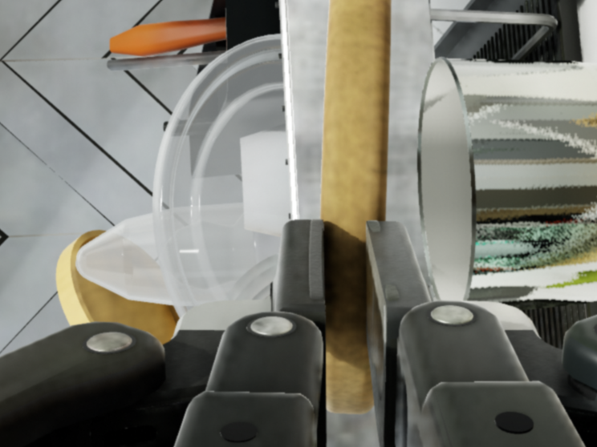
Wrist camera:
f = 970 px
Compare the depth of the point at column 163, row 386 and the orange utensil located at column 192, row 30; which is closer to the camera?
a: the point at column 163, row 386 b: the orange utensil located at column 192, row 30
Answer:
a
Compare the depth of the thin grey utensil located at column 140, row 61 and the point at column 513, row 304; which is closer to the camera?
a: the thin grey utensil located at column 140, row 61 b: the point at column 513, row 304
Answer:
b
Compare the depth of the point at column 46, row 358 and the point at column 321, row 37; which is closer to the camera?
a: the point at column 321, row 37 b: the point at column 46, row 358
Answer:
b
